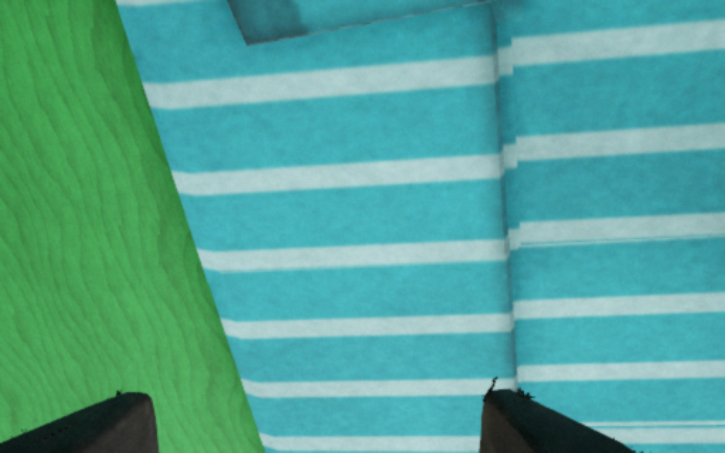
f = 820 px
Q1. in my own camera frame should I move up or down so I'm pointing straight at the point at column 292, row 438
A1. down

Q2. Q: Based on the wrist camera image, which vertical direction must the end effector shift to point directly at the point at column 459, row 411?
A2. down

Q3. does the point at column 642, row 167 fall within 200 millimeters of gripper tips
A3. yes

Q4. How far laterally do the gripper fingers have to travel to be aligned with the point at column 459, row 411?
A4. 36 millimeters right

Q5. Which way, and how far, should the hand shift sideways to be centered on the point at column 292, row 438?
A5. 18 millimeters left

Q6. Along the tool's pointing axis, how far past the tip is the point at column 459, row 411?
A6. 119 millimeters

